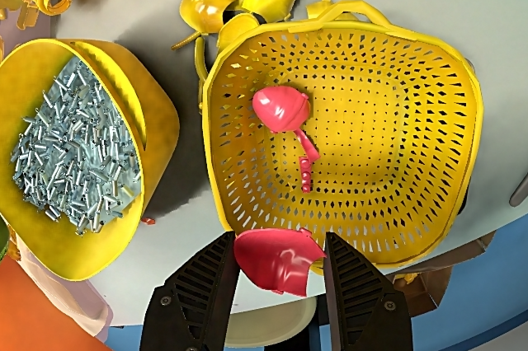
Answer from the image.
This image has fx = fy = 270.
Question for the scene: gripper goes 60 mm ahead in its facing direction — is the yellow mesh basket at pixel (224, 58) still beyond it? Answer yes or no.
No.
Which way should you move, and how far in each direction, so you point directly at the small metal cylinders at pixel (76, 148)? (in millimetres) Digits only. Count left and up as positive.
[191, 39]
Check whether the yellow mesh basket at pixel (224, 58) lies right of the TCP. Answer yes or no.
No.
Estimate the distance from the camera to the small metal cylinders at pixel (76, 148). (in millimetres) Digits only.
186
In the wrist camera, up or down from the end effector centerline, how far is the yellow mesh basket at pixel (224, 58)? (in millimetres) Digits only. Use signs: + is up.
96
